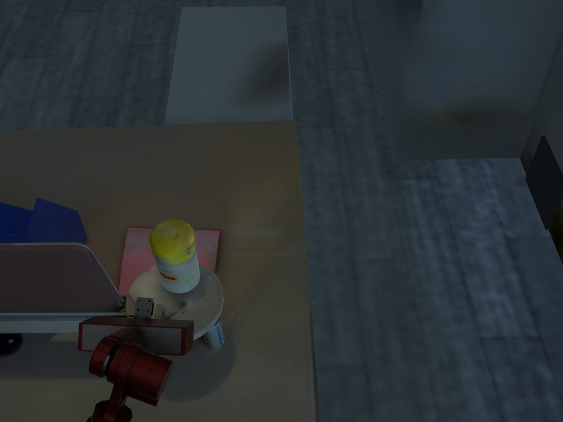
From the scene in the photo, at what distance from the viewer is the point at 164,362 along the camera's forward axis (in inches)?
32.86

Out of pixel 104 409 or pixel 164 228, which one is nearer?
pixel 104 409

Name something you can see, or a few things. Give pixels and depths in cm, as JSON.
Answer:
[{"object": "pink desk screen", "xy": [24, 276], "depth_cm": 114.9}, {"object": "container", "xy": [181, 276], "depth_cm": 118.6}]

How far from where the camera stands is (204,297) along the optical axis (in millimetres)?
1219

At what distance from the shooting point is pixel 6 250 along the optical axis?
1.10 metres

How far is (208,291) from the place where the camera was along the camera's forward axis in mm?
1228

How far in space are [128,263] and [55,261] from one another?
0.34 metres

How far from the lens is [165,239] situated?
115.5 centimetres

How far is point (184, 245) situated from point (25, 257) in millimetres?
270

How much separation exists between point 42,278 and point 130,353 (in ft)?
1.33

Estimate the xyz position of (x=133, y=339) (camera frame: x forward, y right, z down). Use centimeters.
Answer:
(92.0, -21.0, 18.2)

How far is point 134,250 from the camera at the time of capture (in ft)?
4.84

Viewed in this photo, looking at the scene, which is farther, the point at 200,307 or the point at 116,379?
the point at 200,307

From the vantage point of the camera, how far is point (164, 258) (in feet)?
3.75

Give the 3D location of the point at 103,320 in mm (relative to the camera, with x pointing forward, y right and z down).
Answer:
(1019, -280, 171)

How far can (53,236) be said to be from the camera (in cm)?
127.8

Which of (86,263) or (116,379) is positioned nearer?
(116,379)

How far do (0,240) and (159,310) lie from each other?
1.012 ft
